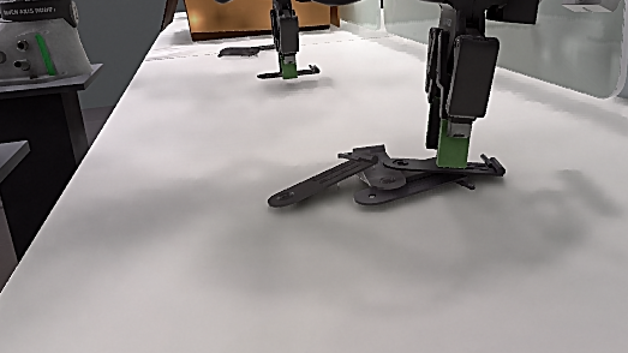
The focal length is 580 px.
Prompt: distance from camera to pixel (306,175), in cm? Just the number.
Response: 52.1

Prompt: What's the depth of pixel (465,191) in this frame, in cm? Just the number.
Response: 45.3

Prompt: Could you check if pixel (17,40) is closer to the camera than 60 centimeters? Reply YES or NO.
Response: NO

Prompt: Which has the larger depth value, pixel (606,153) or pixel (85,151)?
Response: pixel (85,151)

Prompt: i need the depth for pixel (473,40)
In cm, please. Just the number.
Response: 38.1

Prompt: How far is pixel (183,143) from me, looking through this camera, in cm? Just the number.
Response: 65.7

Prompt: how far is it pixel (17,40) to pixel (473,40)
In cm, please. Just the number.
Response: 91.7

